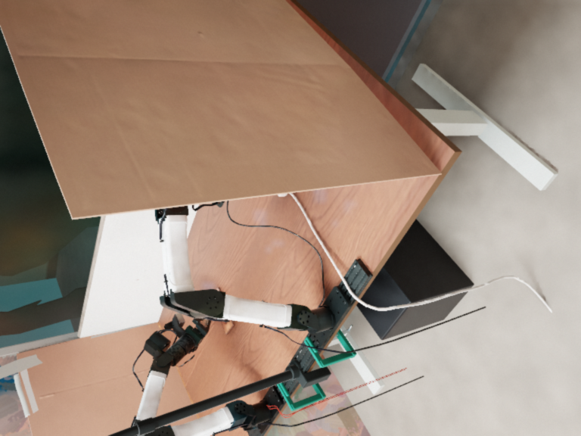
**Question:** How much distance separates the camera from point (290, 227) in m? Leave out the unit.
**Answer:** 1.61

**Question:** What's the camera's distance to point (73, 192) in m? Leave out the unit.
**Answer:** 0.74

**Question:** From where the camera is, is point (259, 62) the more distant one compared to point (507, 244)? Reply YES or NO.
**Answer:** NO.

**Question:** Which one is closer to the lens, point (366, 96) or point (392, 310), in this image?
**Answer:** point (366, 96)

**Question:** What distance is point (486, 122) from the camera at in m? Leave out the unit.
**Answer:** 1.86

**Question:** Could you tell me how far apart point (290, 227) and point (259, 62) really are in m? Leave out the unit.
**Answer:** 0.56

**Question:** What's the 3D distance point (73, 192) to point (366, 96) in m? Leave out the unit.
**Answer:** 0.76

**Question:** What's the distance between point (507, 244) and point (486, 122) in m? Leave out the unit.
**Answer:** 0.43

